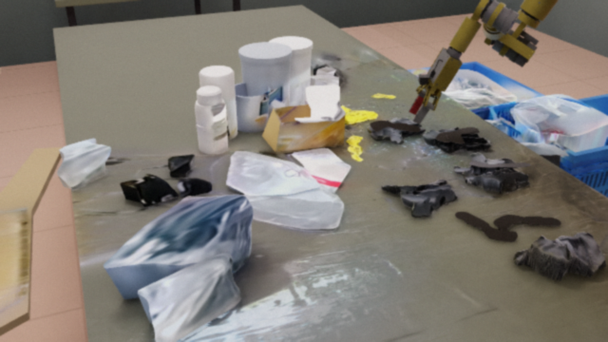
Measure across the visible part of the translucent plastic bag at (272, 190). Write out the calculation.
Actual span: about 29.7 cm
Edges: (227, 180), (343, 206)
Span in the image = sqrt((343 - 227)^2 + (206 - 180)^2) = 119 px
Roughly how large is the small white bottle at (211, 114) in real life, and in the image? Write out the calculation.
Actual span: about 18.7 cm
Edges: (209, 85), (214, 154)
Span in the image = sqrt((214 - 209)^2 + (154 - 85)^2) = 69 px
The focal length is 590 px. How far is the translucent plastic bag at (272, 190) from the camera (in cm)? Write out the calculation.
Depth = focal length * actual span / span in the image = 590 * 29.7 / 119 = 147.3 cm
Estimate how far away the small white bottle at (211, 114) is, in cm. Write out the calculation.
Depth = focal length * actual span / span in the image = 590 * 18.7 / 69 = 159.9 cm
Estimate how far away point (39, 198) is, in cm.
151.0
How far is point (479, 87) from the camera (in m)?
2.630
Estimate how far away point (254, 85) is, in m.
1.764
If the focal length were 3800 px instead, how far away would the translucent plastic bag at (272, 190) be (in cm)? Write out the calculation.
Depth = focal length * actual span / span in the image = 3800 * 29.7 / 119 = 948.4 cm
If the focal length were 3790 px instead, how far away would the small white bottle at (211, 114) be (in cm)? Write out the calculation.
Depth = focal length * actual span / span in the image = 3790 * 18.7 / 69 = 1027.1 cm
